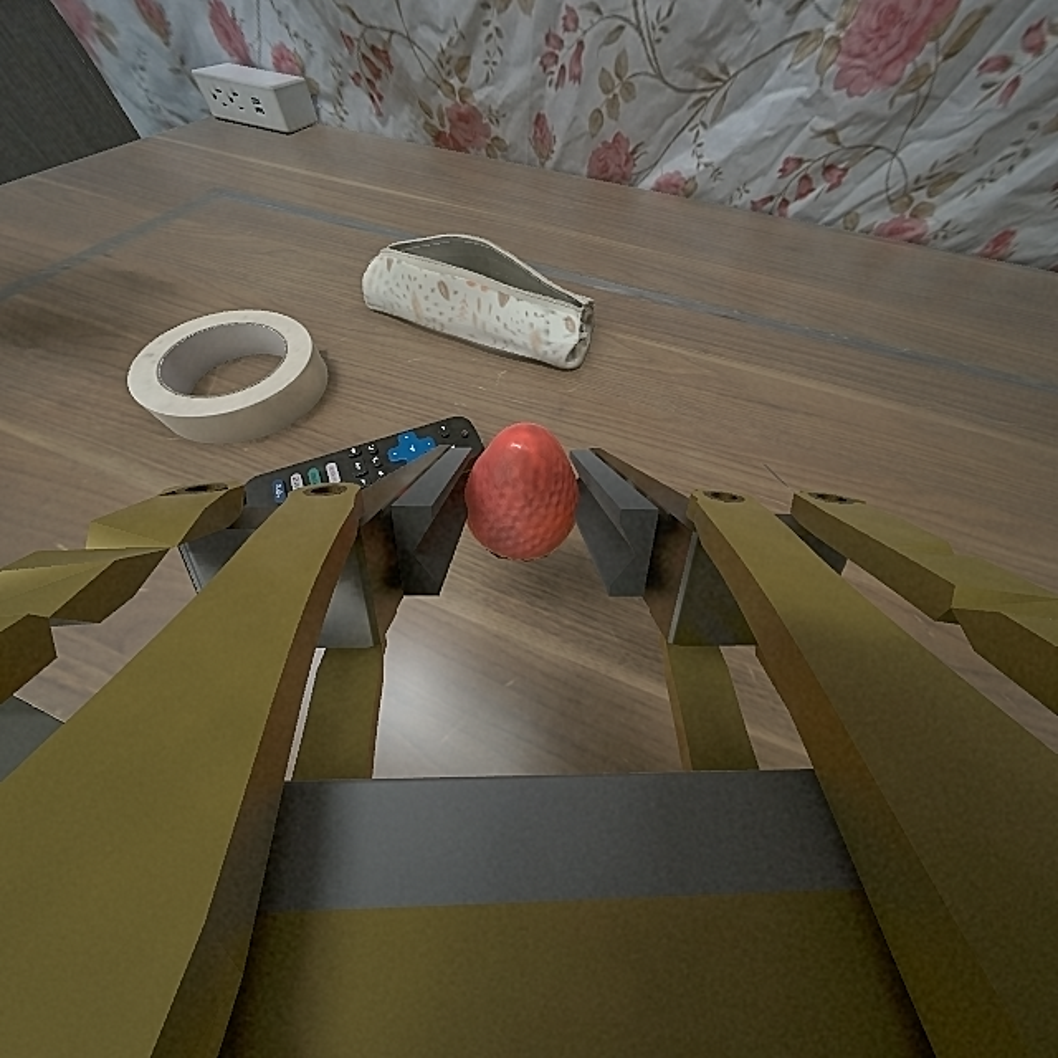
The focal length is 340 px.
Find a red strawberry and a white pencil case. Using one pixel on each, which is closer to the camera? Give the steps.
Red strawberry: at (536, 509), depth ≈ 10.4 cm
White pencil case: at (435, 290), depth ≈ 27.3 cm
Compare the depths: 10.4 < 27.3
Answer: red strawberry
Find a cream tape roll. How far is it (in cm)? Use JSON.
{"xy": [257, 407], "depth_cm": 21.9}
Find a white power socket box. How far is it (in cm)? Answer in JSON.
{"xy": [268, 90], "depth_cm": 47.4}
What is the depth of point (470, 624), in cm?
18.2
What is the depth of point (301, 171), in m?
0.451
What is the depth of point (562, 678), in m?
0.171
